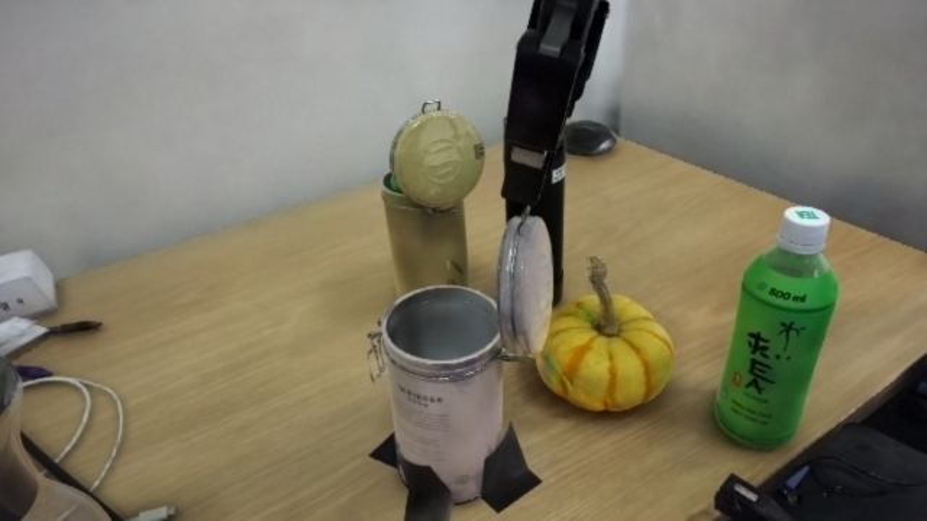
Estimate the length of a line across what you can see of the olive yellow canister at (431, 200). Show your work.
Physical size ≈ 8.8 cm
Opposite edges: (381, 195), (463, 204)
Apparent size = √((463 - 381)² + (204 - 195)²) = 82 px
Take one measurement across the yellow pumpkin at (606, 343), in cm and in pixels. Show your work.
Physical size ≈ 12.2 cm
Opposite edges: (555, 311), (666, 381)
Apparent size = √((666 - 555)² + (381 - 311)²) = 131 px
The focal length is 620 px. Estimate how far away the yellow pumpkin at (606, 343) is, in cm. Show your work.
Depth = focal length · physical size / apparent size = 620 · 12.2 / 131 = 57.7 cm
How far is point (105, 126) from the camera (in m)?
0.872
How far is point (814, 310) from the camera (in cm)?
44.6
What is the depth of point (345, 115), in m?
1.063
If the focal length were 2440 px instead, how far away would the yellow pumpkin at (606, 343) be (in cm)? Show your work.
Depth = focal length · physical size / apparent size = 2440 · 12.2 / 131 = 227.2 cm
